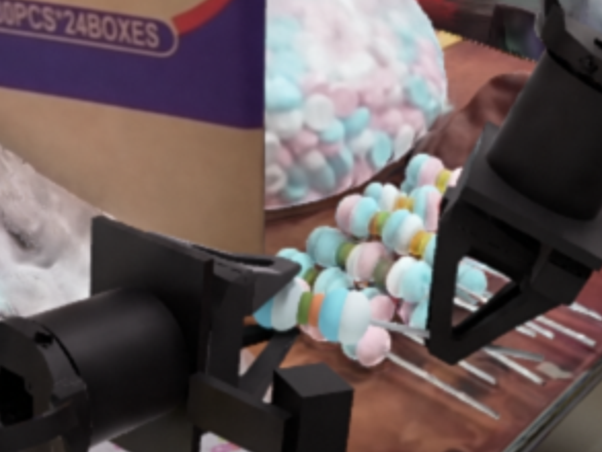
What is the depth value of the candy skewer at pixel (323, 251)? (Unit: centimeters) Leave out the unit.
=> 72
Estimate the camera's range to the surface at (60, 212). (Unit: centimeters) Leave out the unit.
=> 66
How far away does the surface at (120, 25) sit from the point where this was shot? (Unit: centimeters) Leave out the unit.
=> 62
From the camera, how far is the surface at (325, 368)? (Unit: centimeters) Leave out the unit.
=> 40
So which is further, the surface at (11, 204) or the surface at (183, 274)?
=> surface at (11, 204)
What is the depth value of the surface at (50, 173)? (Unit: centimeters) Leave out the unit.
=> 69
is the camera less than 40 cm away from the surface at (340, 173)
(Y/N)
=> N.
